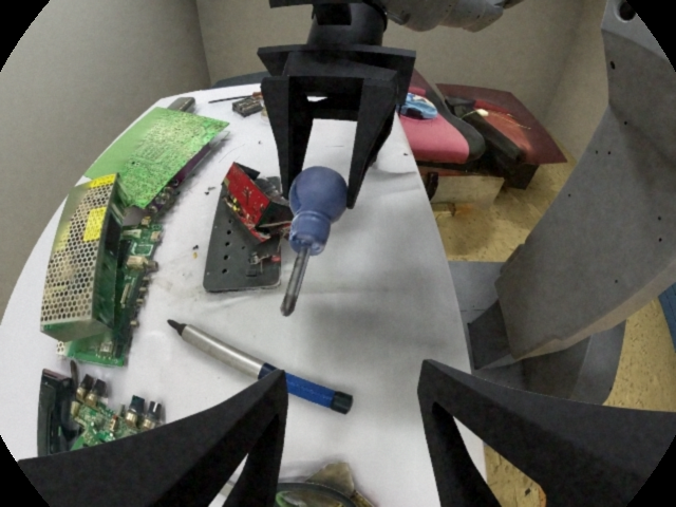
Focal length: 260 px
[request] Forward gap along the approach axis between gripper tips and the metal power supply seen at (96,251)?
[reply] 0.106 meters.
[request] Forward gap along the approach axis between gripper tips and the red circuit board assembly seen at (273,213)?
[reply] 0.192 meters.
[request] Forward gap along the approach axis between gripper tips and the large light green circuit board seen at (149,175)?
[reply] 0.241 meters.
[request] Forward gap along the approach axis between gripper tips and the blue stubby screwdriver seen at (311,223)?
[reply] 0.073 meters.
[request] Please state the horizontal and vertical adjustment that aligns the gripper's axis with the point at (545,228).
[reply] Right by 0.307 meters, then up by 0.028 meters.
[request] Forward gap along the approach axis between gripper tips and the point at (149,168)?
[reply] 0.250 meters.
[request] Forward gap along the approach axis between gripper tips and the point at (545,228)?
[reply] 0.245 meters.
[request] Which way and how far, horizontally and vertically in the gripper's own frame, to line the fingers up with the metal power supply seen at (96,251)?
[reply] Left by 0.235 meters, then up by 0.021 meters.
